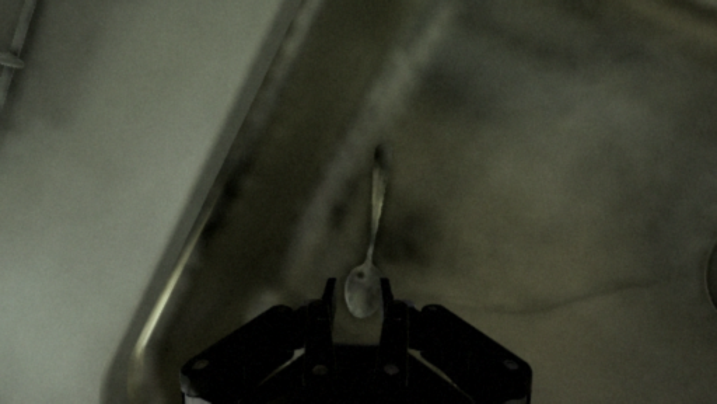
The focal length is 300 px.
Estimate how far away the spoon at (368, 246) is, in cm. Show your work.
Actual size ≈ 15.5 cm
Opposite edges: (359, 316), (383, 143)
Size in pixels = √((383 − 359)² + (316 − 143)²) = 175 px
Distance from the camera = focal length × actual size / size in pixels = 300 × 15.5 / 175 = 26.6 cm
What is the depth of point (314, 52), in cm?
14.9
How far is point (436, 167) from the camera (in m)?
0.252
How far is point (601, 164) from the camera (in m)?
0.231
